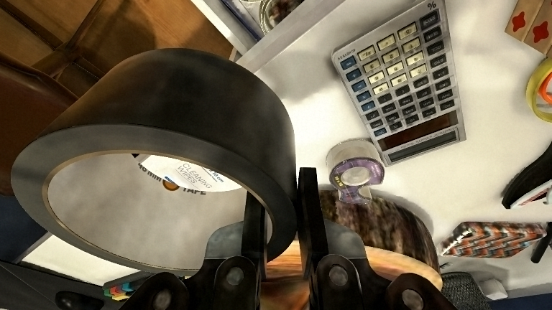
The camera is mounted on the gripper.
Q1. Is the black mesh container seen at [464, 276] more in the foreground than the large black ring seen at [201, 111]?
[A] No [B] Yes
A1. [A]

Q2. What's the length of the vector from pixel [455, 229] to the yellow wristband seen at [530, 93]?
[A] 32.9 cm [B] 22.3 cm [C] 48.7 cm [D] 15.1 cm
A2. [B]

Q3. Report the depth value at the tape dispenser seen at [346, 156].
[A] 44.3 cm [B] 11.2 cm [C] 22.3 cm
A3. [C]

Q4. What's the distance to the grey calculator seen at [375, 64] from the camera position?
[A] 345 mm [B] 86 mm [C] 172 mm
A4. [C]

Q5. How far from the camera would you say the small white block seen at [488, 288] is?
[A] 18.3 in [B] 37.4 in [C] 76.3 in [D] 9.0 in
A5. [A]

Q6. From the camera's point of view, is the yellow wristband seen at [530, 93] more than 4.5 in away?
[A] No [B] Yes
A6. [B]

